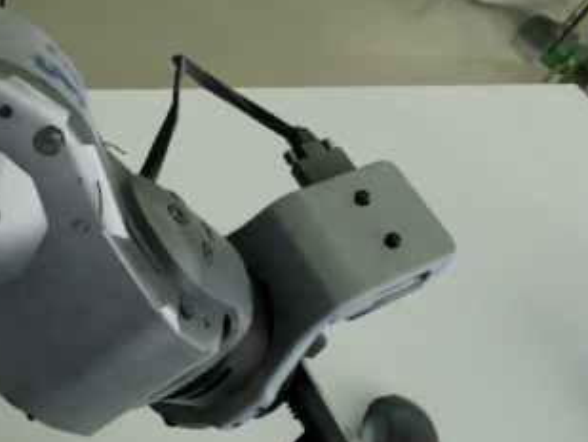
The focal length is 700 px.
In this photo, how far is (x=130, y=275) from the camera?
15.0 centimetres

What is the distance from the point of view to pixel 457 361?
2.066 feet

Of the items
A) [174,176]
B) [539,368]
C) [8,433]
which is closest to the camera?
[8,433]

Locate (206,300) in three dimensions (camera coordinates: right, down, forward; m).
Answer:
(-0.022, 0.019, 0.174)

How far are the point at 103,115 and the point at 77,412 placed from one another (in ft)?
1.58

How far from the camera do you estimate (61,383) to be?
15.6cm

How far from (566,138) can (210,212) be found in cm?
71.6

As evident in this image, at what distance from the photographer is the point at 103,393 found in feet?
0.53

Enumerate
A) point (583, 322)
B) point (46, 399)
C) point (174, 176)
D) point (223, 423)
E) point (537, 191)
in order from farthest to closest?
point (537, 191) → point (583, 322) → point (174, 176) → point (223, 423) → point (46, 399)

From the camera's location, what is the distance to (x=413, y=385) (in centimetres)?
58.4

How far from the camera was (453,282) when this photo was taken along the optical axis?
0.70 meters

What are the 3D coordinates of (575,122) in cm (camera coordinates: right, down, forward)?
(47.1, -16.4, 115.9)

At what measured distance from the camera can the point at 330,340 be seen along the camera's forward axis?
0.57 metres

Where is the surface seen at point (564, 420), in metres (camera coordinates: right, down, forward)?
(0.249, 0.183, 0.649)

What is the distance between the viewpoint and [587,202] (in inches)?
38.46

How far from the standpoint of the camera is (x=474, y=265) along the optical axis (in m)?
0.74

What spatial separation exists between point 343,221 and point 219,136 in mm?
444

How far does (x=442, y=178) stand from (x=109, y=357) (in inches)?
27.88

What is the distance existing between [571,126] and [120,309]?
1117 mm

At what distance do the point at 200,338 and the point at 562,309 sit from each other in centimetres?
68.3

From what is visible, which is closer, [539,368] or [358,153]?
[539,368]

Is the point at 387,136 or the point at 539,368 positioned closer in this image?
the point at 539,368

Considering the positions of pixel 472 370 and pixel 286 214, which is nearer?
pixel 286 214
